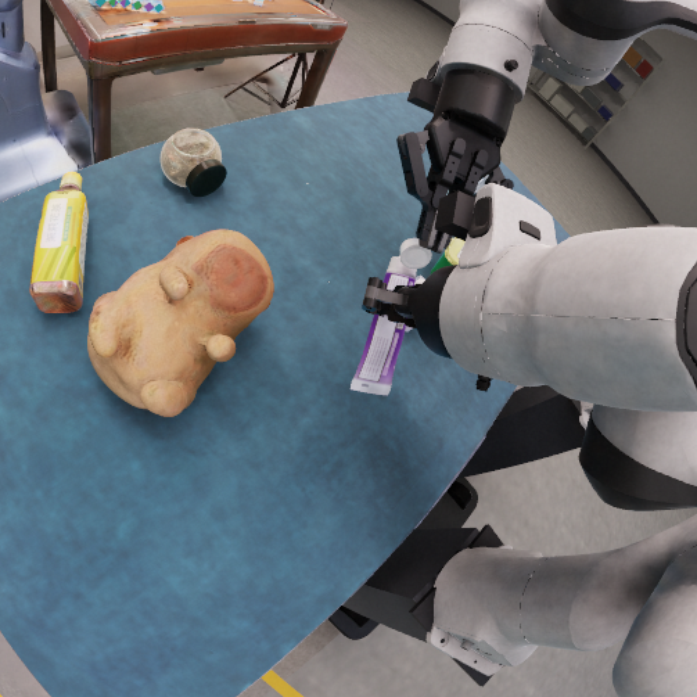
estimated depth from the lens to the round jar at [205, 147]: 48 cm
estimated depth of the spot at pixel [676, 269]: 11 cm
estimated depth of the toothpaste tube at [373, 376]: 42 cm
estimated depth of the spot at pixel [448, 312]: 24 cm
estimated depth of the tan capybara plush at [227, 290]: 34 cm
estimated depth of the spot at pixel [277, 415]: 46 cm
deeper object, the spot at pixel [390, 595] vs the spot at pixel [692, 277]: the spot at pixel [390, 595]
